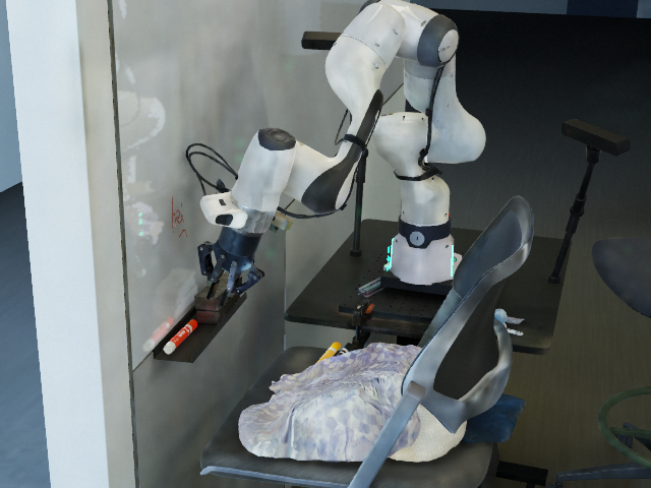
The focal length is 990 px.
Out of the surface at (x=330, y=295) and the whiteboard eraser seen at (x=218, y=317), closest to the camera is the whiteboard eraser seen at (x=218, y=317).
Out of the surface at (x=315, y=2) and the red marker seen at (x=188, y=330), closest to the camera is the red marker seen at (x=188, y=330).
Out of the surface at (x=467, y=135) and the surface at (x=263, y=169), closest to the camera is the surface at (x=263, y=169).
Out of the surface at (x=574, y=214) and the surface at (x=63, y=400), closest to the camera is the surface at (x=63, y=400).
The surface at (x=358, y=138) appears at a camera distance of 1.80 metres.
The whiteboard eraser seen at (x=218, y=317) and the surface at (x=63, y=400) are 0.38 metres apart.
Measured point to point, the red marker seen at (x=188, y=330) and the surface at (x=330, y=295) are 0.55 metres apart.
